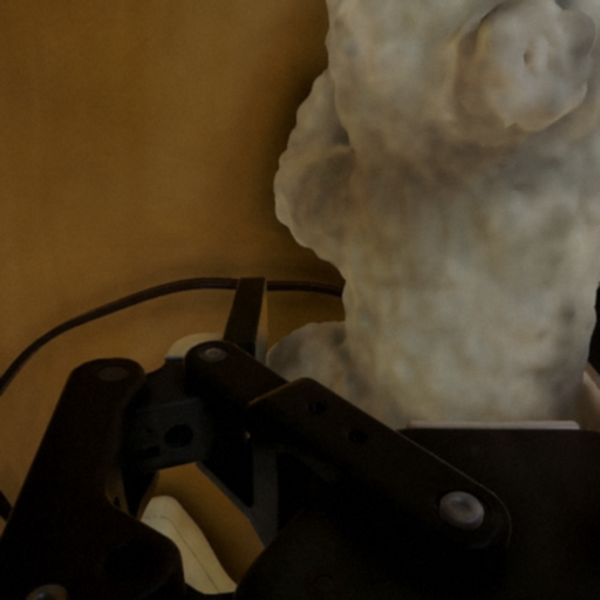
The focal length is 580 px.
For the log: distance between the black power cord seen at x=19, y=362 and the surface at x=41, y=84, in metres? 0.085 meters.
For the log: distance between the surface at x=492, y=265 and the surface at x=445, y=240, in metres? 0.011 meters.
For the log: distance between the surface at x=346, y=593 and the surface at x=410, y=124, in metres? 0.080 meters.
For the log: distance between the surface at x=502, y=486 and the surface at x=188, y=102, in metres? 0.144 meters.
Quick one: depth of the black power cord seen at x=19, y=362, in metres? 0.174 meters.
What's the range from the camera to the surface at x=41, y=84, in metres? 0.178 meters.
